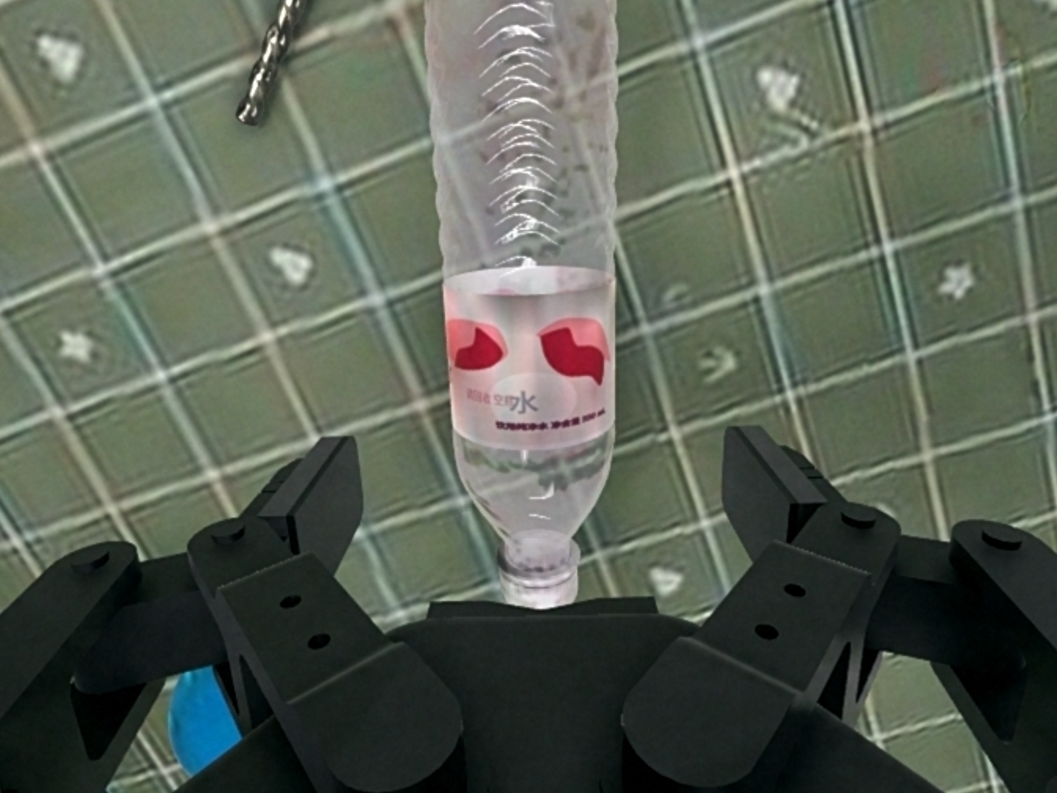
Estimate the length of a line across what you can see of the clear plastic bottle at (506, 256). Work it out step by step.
Real size ≈ 5.4 cm
Opposite edges: (443, 256), (613, 256)
Size in the image = 613 - 443 = 170 px
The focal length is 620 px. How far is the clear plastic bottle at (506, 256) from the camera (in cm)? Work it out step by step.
Depth = focal length · real size / size in the image = 620 · 5.4 / 170 = 19.7 cm
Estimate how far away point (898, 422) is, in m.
0.262
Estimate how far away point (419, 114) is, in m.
0.231
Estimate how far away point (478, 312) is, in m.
0.193
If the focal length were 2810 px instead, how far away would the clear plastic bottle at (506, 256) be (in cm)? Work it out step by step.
Depth = focal length · real size / size in the image = 2810 · 5.4 / 170 = 89.3 cm
